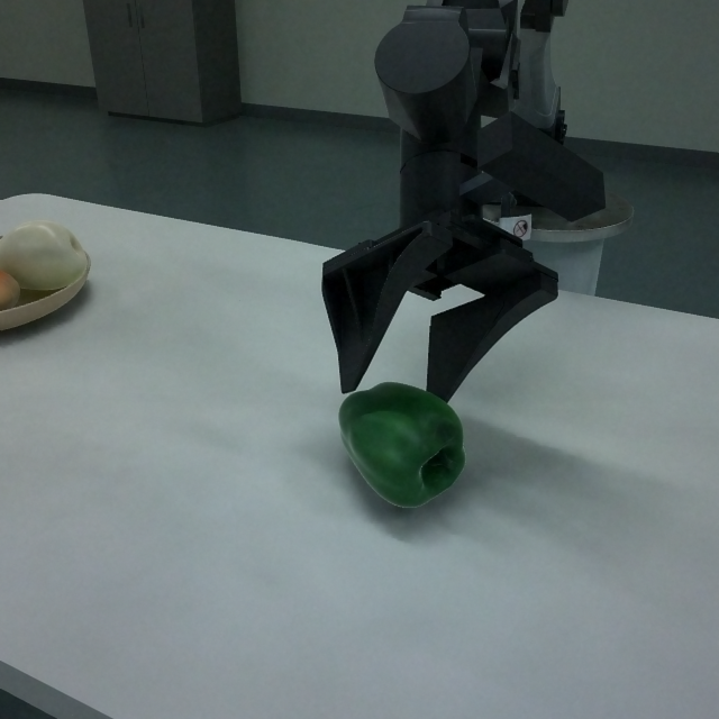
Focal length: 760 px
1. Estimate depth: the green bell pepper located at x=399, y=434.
around 0.457 meters
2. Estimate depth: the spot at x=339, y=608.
around 0.413 meters
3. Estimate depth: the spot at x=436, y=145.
around 0.502 meters
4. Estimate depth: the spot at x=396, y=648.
around 0.389 meters
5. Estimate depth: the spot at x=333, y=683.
around 0.371 meters
